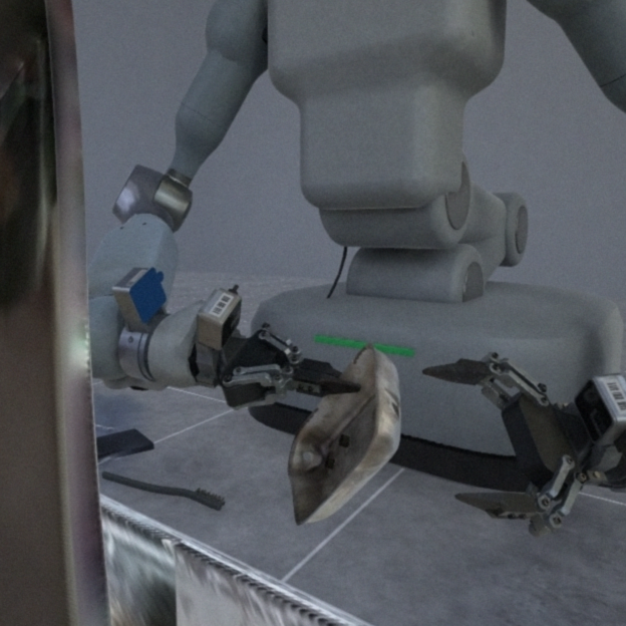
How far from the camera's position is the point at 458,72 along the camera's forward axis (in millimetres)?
629

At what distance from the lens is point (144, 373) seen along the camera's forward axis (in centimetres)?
53.3

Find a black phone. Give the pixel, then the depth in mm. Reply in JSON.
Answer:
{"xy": [117, 445], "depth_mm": 870}

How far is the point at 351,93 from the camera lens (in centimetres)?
66.6

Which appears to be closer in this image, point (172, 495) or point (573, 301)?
point (172, 495)

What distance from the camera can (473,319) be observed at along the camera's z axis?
69.8cm

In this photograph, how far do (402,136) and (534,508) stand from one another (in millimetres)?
443

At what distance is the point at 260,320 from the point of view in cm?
87.8

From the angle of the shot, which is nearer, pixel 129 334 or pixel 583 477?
pixel 583 477

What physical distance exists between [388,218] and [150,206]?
359 mm

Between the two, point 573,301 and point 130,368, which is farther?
point 573,301

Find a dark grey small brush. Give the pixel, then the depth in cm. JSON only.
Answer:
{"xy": [202, 494], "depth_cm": 72.2}

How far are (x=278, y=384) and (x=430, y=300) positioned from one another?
0.397m

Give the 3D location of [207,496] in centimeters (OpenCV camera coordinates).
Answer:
(-14.7, 25.3, 72.0)

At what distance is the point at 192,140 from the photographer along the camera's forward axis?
0.824 meters

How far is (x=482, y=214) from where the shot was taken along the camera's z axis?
887 millimetres

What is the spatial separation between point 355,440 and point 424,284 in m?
0.381

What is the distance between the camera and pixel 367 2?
619 millimetres

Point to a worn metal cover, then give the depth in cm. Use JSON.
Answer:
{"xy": [353, 423], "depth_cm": 49.7}

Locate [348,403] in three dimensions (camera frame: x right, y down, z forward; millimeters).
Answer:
(33, 85, 490)
